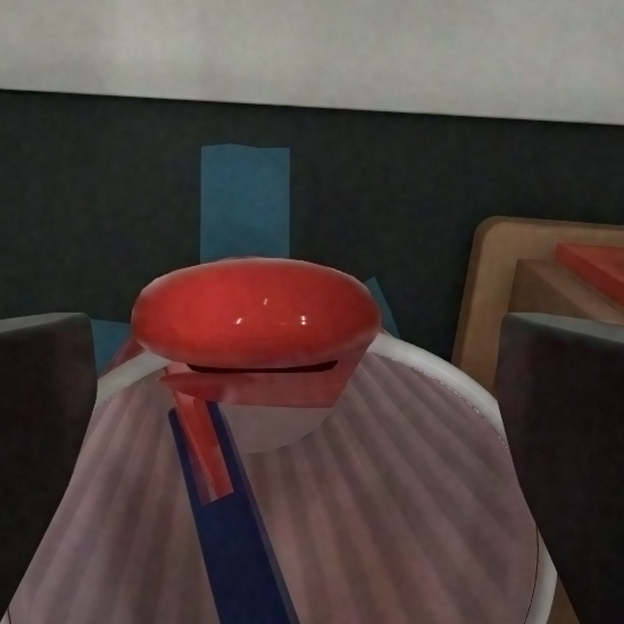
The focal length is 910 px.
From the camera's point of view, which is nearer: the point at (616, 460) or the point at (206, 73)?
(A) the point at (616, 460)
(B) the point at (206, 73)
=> A
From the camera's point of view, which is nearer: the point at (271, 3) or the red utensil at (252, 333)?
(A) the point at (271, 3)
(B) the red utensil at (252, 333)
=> B
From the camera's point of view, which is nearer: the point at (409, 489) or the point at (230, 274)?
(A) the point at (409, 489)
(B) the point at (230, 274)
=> B
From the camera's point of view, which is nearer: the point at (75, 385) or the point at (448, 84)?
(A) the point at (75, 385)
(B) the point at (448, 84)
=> A
